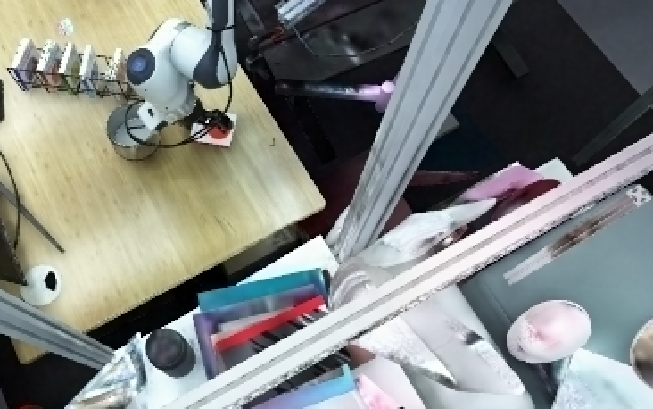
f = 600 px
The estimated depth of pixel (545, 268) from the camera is 4.5 ft.
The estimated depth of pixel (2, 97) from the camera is 4.7 ft.
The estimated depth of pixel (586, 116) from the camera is 8.1 ft.
